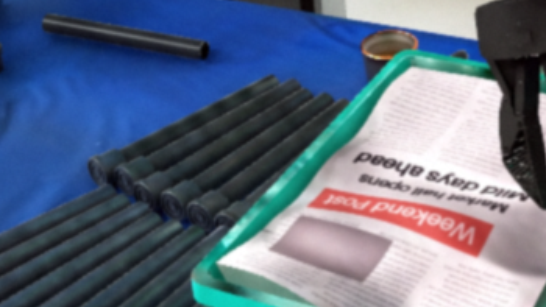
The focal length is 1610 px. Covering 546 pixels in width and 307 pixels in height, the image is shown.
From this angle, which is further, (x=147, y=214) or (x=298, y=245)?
(x=147, y=214)

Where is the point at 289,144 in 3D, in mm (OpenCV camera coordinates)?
(17, -10, 1689)

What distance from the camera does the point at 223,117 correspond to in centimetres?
174.4

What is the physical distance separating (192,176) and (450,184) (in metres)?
0.361

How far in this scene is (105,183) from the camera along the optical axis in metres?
1.686

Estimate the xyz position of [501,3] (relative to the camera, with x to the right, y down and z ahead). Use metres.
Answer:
(0.184, -0.120, 1.305)

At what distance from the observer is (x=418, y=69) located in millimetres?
1553

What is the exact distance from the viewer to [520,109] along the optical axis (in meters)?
1.319

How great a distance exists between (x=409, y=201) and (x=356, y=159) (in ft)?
0.283

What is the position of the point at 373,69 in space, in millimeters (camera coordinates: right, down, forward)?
(111, -93, 1788)

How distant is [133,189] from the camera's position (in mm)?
1652

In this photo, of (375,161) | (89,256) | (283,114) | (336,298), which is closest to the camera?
(336,298)

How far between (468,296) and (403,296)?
0.172 ft

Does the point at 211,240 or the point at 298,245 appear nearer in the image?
the point at 298,245

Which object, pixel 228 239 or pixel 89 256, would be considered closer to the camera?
pixel 228 239

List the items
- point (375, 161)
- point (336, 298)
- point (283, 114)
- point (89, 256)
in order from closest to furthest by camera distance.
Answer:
point (336, 298) → point (375, 161) → point (89, 256) → point (283, 114)

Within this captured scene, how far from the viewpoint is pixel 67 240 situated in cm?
158.0

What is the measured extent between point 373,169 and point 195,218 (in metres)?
0.255

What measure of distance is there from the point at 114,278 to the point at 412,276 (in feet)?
1.146

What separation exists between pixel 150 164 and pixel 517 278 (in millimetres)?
505

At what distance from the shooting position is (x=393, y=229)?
1.344 meters

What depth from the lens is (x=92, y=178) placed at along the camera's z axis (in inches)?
67.10

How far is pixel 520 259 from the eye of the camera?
1313mm
